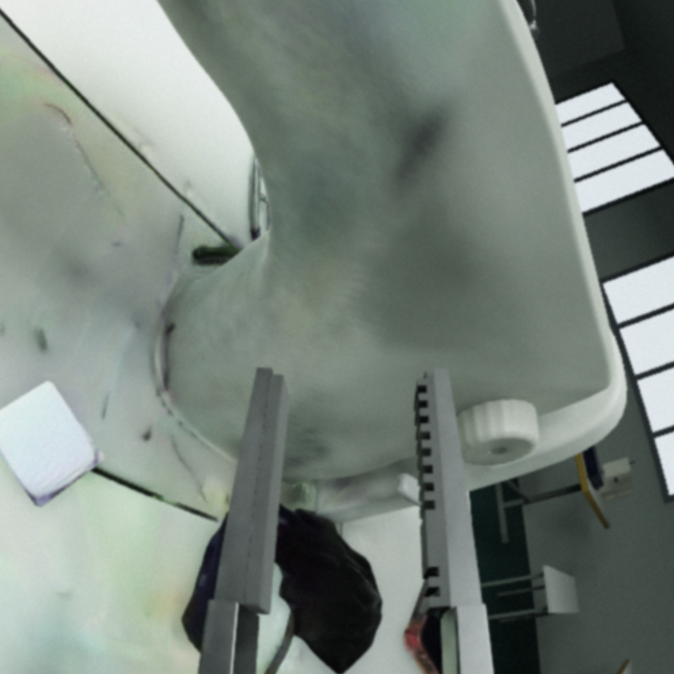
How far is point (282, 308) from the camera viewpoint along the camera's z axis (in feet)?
0.66

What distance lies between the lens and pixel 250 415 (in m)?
0.11

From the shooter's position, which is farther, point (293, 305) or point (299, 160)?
point (293, 305)

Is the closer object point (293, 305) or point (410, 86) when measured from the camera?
point (410, 86)

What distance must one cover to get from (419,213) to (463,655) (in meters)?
0.11

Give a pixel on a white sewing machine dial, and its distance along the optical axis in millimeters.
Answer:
[507,442], 229 millimeters

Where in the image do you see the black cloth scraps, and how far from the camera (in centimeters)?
(313, 555), 29.6 centimeters

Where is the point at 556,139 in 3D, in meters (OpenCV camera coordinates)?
(0.061, -0.054, 0.124)

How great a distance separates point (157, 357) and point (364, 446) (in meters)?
0.12

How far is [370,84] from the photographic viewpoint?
11.2 cm

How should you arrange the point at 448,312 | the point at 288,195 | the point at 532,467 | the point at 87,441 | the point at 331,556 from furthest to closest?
1. the point at 331,556
2. the point at 532,467
3. the point at 87,441
4. the point at 448,312
5. the point at 288,195

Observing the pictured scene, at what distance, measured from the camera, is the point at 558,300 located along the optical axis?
0.18 m

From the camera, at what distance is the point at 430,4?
9.4 centimetres

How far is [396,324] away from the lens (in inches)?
7.41

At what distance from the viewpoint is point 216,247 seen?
1.034ft

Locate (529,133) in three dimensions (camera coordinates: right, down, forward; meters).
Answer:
(0.051, -0.054, 0.121)

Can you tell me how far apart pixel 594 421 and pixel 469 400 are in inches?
3.40

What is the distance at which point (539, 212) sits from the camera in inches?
5.57

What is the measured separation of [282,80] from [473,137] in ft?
0.17
